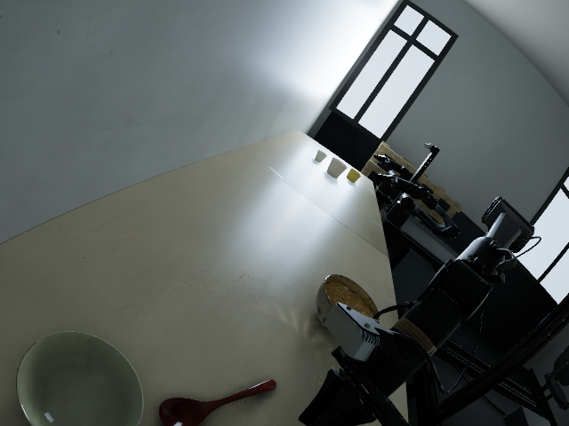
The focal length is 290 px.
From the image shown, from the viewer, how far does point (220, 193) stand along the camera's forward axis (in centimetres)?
73.1

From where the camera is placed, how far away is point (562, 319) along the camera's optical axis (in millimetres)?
317

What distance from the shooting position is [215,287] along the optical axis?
1.532 feet

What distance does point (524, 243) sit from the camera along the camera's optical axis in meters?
0.383

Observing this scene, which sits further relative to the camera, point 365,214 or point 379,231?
point 365,214

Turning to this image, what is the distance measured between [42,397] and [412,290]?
1.700 m

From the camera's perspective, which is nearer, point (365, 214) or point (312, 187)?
point (312, 187)

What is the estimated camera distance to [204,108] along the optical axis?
63.5 cm

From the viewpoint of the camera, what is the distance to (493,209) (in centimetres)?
41.1

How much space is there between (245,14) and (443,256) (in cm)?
171.6

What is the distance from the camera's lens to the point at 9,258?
0.263 meters

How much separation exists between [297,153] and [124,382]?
4.704 ft

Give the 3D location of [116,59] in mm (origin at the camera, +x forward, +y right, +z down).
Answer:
(302, -216, -199)

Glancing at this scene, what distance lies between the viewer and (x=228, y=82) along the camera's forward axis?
64.9 cm

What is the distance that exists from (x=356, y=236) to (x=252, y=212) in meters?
0.447

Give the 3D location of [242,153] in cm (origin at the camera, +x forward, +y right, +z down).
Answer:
(106.4, -15.5, -21.8)

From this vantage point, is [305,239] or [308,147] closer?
[305,239]
